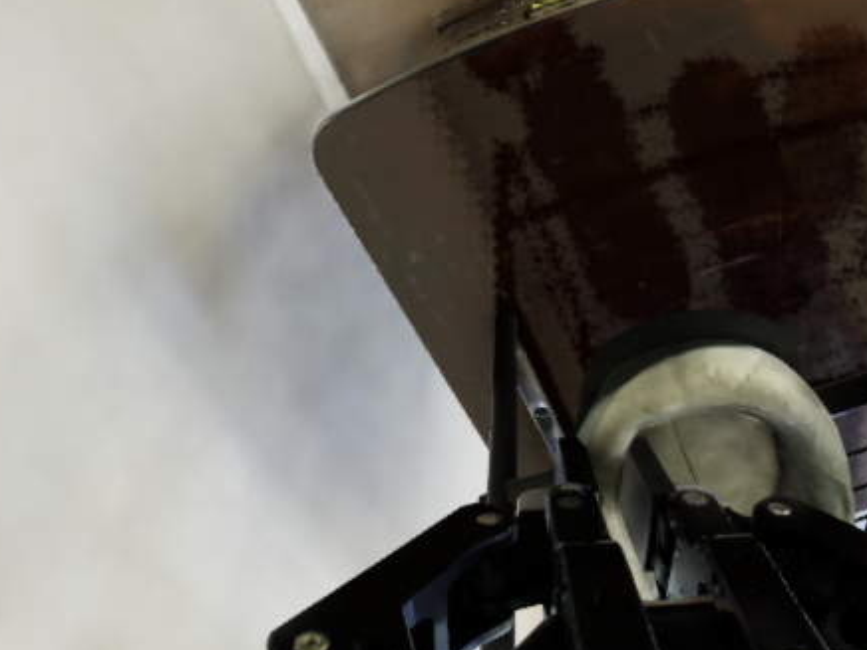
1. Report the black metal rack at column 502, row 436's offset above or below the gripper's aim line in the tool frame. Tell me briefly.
It's 3.6 centimeters down in the gripper's frame.
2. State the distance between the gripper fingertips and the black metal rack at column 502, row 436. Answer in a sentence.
The fingertips are 12.3 centimeters from the black metal rack at column 502, row 436.
